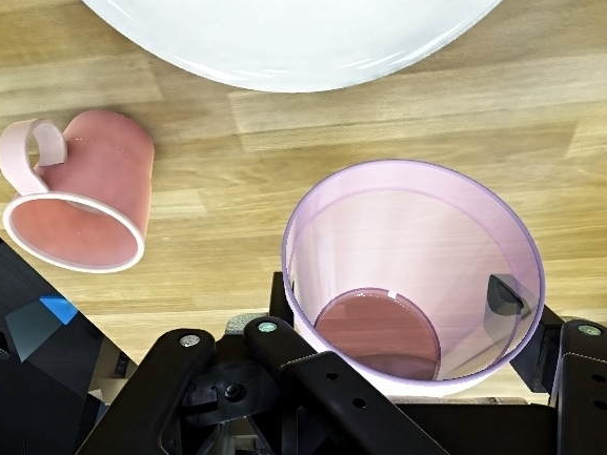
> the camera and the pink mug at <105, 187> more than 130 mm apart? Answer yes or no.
yes
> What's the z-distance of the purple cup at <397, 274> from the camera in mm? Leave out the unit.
202
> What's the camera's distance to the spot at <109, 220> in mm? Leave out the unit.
255
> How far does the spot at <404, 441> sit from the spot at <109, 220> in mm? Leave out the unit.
222
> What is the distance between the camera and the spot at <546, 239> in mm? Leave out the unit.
324
